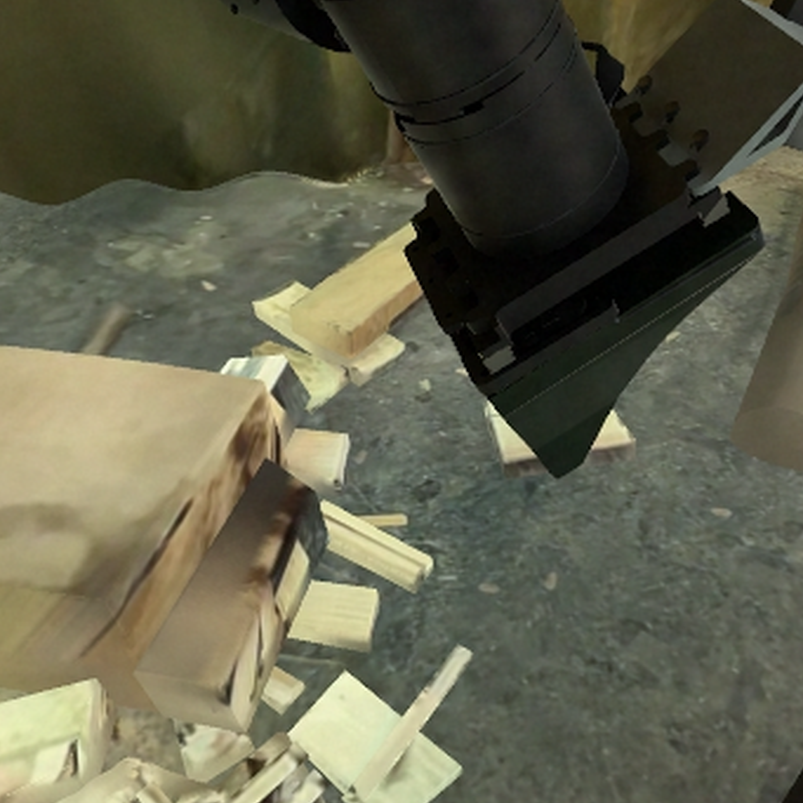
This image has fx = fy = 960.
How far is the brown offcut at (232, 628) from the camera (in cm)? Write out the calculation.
True size ≈ 8.5 cm
Opposite edges: (178, 720), (315, 492)
Size in pixels = √((315 - 178)² + (720 - 492)²) = 266 px
Distance = focal length · true size / size in pixels = 960 · 8.5 / 266 = 30.7 cm
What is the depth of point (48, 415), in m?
0.327
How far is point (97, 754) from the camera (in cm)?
30.8
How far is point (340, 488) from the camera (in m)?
0.380
